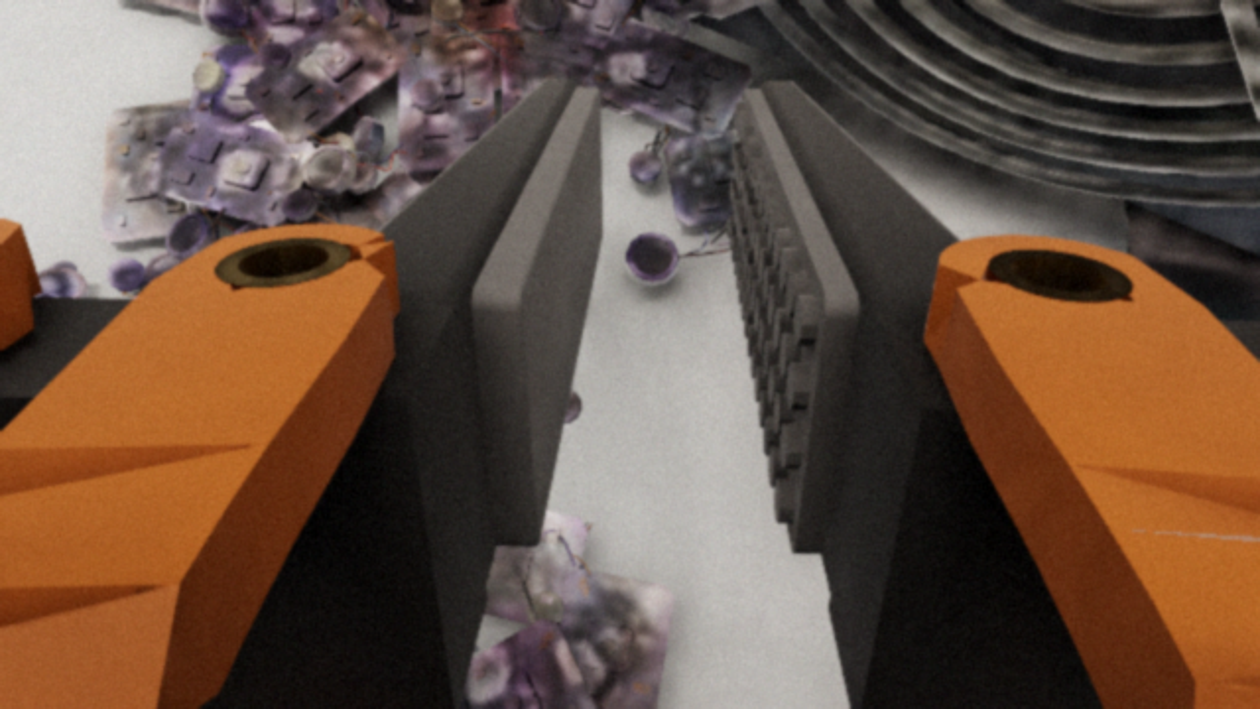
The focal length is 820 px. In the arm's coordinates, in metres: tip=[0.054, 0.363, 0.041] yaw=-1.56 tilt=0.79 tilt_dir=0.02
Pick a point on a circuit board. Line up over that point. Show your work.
Circuit board: at (693, 172)
Going straight down, the gripper lands at: (665, 248)
Gap right in the image ≈ 0.004 m
Gap up in the image ≈ 0.012 m
Image right, in the arm's axes = (cos(yaw), sin(yaw)) = (cos(-1.56), sin(-1.56)) = (0.011, -1.000)
Image up, in the arm's axes = (-sin(yaw), cos(yaw)) = (1.000, 0.011)
Move = gap right * image right + gap up * image up = 0.004 * (0.011, -1.000) + 0.012 * (1.000, 0.011) = (0.012, -0.004) m
Target = tip + move = (0.054, 0.363) + (0.012, -0.004) = (0.066, 0.359) m
Distance to move = sqrt(0.012^2 + (-0.004)^2) = 0.013 m
Lined up before the move (within 0.02 m)? 0.013 < 0.02, so yes
